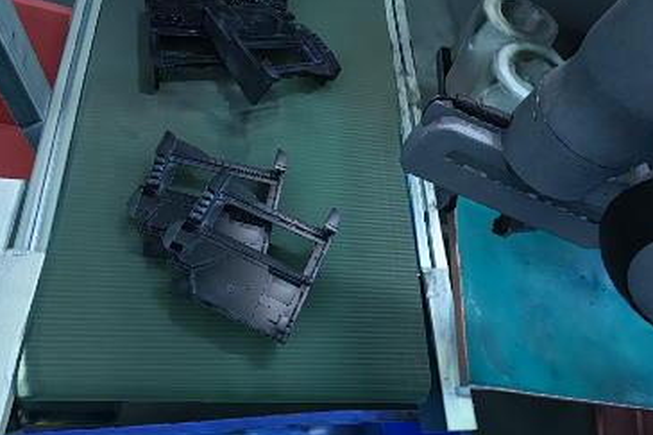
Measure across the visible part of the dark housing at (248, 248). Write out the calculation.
Real size ≈ 17.6 cm
Edge pixels: (180, 218), (314, 278)
Size in pixels = √((314 - 180)² + (278 - 218)²) = 147 px
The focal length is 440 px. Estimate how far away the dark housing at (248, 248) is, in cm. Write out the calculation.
Depth = focal length · real size / size in pixels = 440 · 17.6 / 147 = 52.7 cm
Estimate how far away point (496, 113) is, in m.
0.333
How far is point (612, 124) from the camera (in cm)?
26.5
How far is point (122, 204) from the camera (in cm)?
59.3
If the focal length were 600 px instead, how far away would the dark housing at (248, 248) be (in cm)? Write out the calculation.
Depth = focal length · real size / size in pixels = 600 · 17.6 / 147 = 71.8 cm
